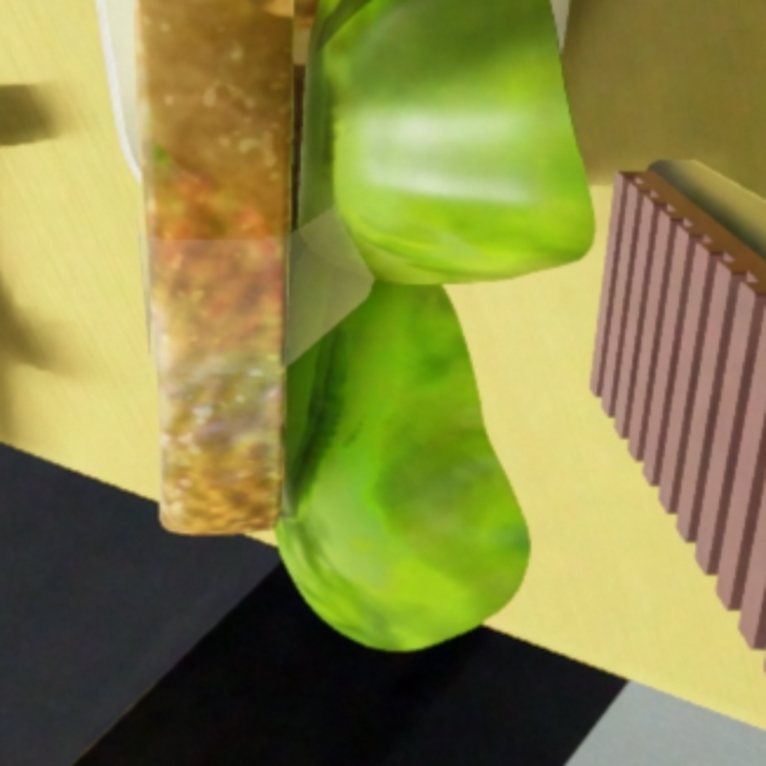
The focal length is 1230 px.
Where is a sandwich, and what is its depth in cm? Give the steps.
Position in the image: (384, 104)
Endpoints: (134, 82), (563, 75)
Size in the image = √((563 - 134)² + (82 - 75)²) = 429 px
Physical size ≈ 3.9 cm
Distance = focal length · physical size / size in the image = 1230 · 3.9 / 429 = 11.2 cm
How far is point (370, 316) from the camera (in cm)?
13.9
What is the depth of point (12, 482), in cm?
154.3
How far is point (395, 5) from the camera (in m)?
0.104
